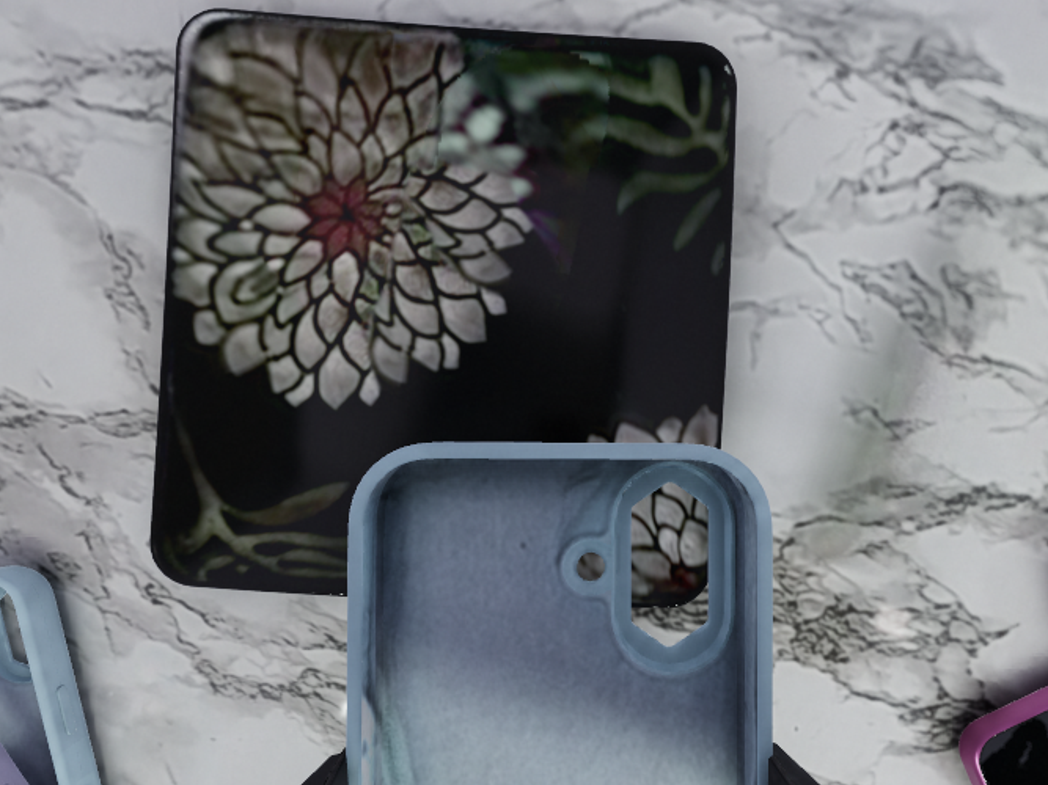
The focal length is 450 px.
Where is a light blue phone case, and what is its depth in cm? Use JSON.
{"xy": [448, 781], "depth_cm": 8.8}
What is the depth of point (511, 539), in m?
0.09
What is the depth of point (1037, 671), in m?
0.18
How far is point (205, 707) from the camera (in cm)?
17.7
